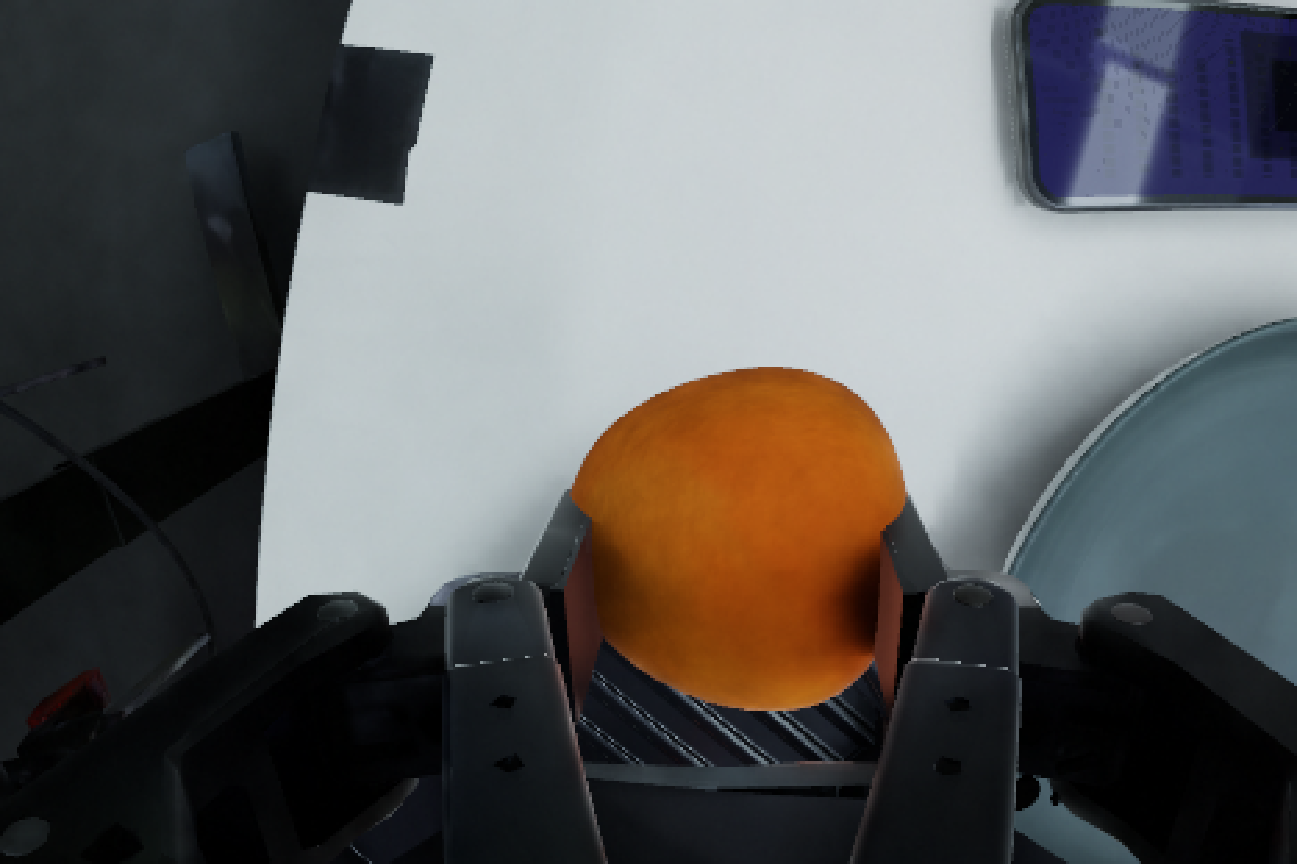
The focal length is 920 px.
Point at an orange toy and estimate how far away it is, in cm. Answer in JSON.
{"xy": [748, 579], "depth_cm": 12.5}
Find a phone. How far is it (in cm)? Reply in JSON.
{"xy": [1226, 137], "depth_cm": 26.2}
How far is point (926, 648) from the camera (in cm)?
9.4
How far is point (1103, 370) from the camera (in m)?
0.29
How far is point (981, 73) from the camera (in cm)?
26.8
